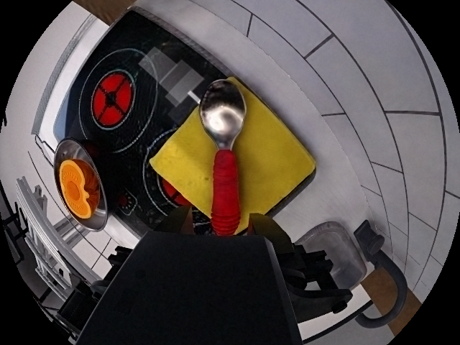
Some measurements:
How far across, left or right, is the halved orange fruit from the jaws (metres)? left by 0.137 meters
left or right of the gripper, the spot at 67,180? left
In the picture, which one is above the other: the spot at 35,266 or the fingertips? the fingertips
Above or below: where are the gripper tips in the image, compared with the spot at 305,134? below
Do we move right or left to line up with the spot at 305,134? right
